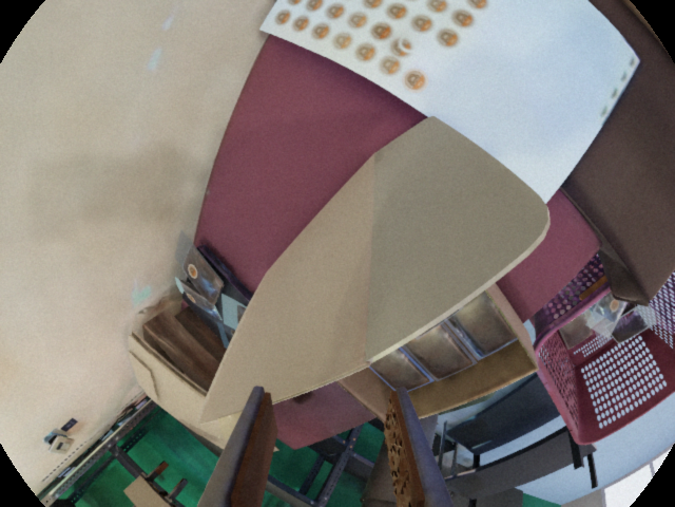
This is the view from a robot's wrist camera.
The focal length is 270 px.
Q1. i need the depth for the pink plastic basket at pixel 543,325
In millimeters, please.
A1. 406 mm.

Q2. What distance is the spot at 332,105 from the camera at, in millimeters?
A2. 362 mm.

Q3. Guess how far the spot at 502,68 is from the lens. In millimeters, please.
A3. 224 mm.

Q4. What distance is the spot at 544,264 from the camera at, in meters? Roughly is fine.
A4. 0.32 m.

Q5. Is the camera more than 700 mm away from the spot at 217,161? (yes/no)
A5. No.

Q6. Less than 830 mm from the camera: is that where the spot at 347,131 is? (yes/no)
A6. Yes.

